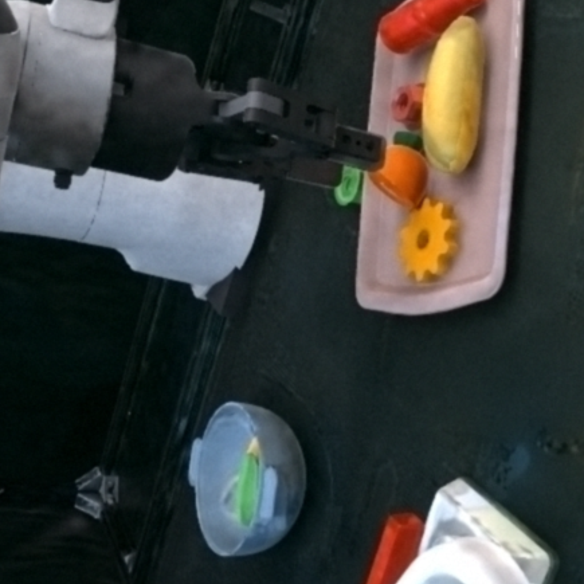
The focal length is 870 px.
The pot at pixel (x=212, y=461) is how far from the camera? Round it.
approximately 29 inches

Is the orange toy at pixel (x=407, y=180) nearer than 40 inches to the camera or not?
yes

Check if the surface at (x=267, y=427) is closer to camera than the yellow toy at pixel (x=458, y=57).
no

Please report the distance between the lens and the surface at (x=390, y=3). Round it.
approximately 26 inches

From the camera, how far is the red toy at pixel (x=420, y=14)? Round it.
approximately 22 inches

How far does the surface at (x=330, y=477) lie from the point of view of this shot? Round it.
approximately 25 inches

